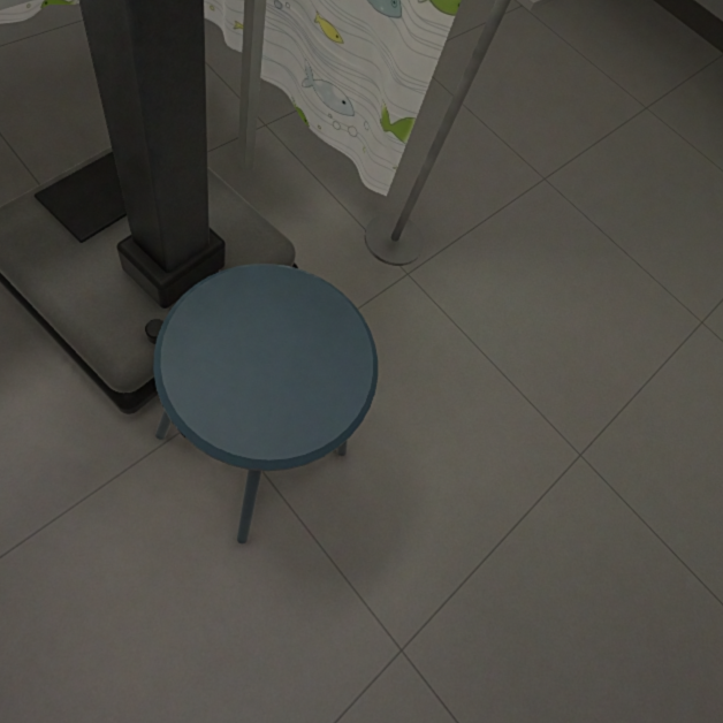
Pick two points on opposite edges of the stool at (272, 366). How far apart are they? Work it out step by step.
Real size ≈ 31.2 cm
Edge pixels: (188, 441), (349, 299)
Apparent size = sqrt((349 - 188)^2 + (441 - 299)^2) = 215 px
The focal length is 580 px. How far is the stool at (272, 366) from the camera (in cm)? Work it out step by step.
Distance from the camera = focal length * real size / apparent size = 580 * 31.2 / 215 = 84.2 cm
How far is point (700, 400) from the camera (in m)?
1.490
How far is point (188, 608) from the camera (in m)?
1.062
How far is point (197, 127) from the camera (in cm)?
81.2
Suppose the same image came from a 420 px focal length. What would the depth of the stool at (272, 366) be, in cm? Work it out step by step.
Distance from the camera = focal length * real size / apparent size = 420 * 31.2 / 215 = 60.9 cm
